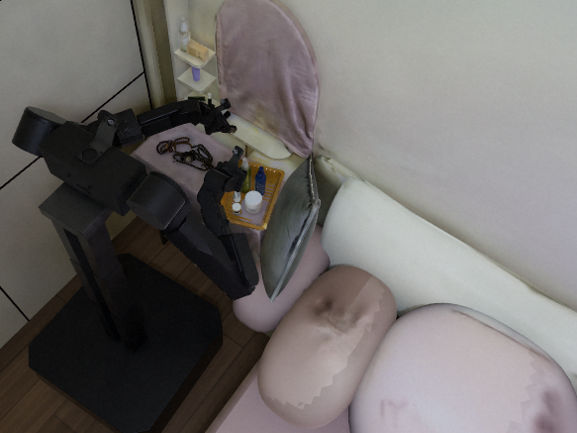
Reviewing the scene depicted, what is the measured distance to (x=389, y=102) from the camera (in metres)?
1.781

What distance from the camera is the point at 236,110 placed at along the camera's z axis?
2.188 m

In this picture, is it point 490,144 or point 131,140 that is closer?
point 490,144

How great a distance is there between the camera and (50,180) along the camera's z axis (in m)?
2.170

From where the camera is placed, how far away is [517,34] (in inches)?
53.93

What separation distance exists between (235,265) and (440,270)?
738 mm

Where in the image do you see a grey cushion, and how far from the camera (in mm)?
(304, 203), 1839 mm

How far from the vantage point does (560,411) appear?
1.741m

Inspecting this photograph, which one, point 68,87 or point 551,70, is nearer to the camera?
point 551,70

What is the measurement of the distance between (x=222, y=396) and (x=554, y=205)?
1.555 meters

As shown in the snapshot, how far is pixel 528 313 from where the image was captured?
6.142 feet

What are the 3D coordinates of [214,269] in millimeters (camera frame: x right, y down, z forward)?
(-208, 146, 1588)

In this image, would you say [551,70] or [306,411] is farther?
[306,411]

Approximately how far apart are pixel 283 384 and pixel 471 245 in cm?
82.4

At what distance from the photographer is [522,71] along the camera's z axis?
1432mm

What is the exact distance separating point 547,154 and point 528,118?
122 mm

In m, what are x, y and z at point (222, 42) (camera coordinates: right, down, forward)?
(-0.228, -0.598, 1.943)

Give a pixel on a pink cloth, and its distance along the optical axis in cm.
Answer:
[271,37], 178.4 cm

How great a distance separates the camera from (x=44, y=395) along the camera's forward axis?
2.402 m
